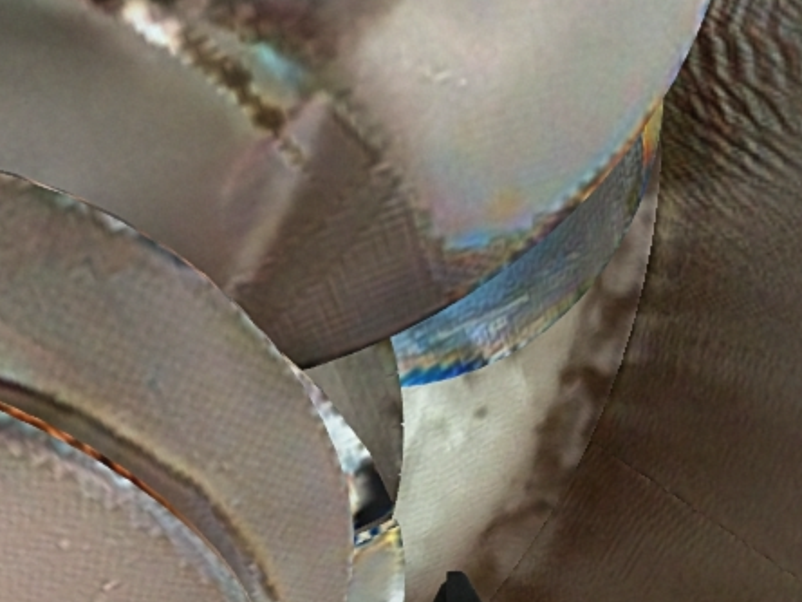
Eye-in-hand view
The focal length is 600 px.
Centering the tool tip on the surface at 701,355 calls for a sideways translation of 4.7cm to the right.
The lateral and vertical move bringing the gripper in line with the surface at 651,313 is 4.1cm to the right and 4.7cm up.
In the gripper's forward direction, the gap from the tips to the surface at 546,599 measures 0.8cm.
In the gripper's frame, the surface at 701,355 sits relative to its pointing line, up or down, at 4.4cm up.
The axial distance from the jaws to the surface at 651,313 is 3.2cm.
